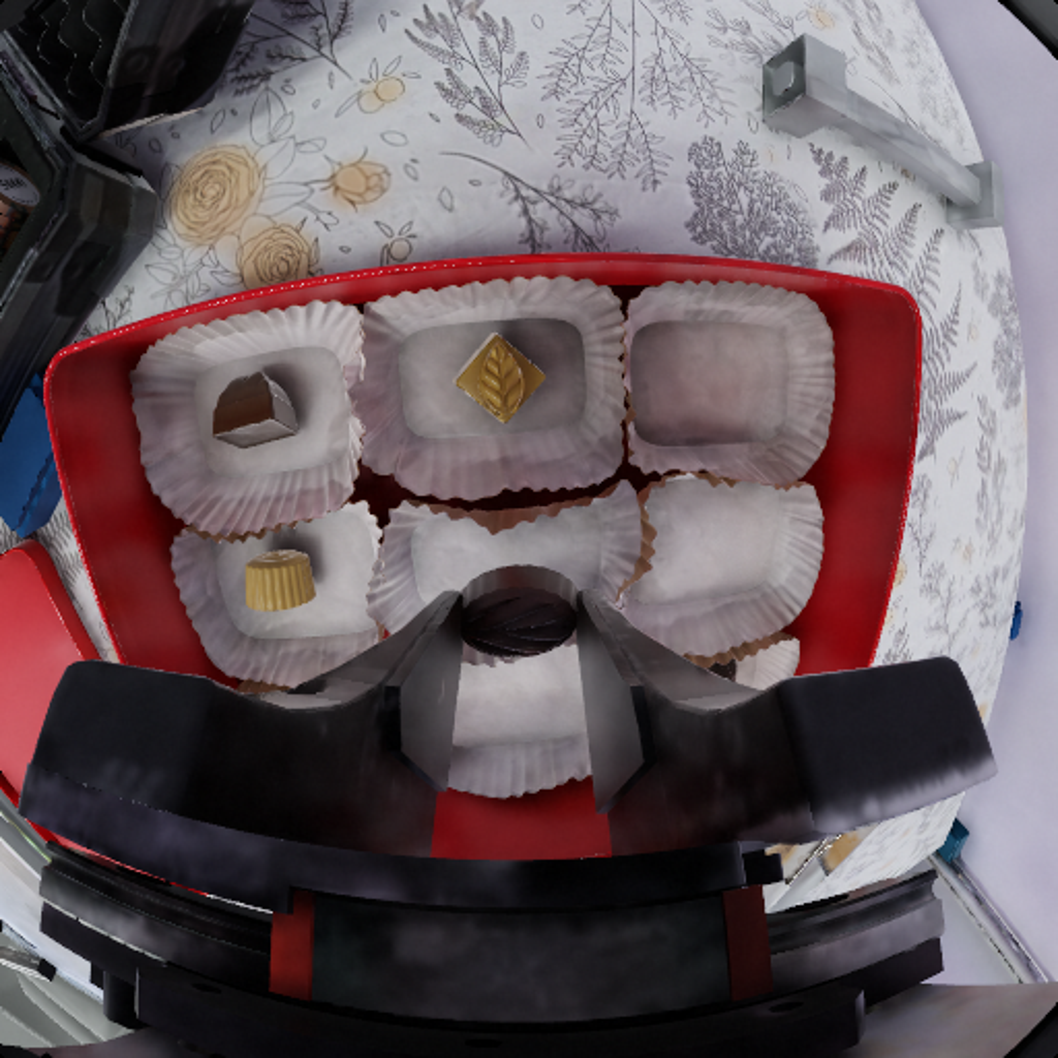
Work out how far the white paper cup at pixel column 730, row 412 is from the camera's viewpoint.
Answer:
178 millimetres
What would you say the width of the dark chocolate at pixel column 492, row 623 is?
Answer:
32 millimetres
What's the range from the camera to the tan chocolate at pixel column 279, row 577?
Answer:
156 millimetres
